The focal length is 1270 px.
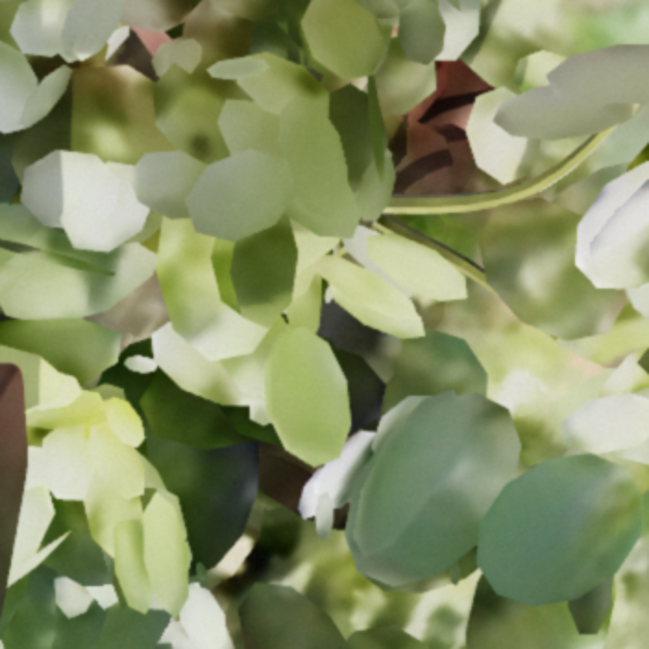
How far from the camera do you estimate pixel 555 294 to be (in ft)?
0.510

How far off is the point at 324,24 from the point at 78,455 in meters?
0.051

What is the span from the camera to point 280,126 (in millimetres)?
104

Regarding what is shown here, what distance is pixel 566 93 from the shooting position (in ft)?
0.380

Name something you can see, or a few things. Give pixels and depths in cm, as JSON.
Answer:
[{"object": "small leafy weed", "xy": [407, 342], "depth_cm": 18.5}]

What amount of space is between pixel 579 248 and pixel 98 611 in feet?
0.237

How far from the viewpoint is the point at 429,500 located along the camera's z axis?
14.7 centimetres

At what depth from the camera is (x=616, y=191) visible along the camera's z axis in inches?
5.05

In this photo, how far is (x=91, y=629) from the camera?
0.154 metres

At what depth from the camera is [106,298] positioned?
0.140 metres

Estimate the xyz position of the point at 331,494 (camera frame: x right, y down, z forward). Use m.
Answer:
(0.001, 0.019, 0.147)

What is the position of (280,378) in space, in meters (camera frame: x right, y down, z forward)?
(-0.004, 0.005, 0.118)

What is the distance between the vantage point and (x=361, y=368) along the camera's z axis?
14.5cm

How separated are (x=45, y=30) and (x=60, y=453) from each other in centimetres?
4.1

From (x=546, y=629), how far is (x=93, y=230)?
0.084 meters
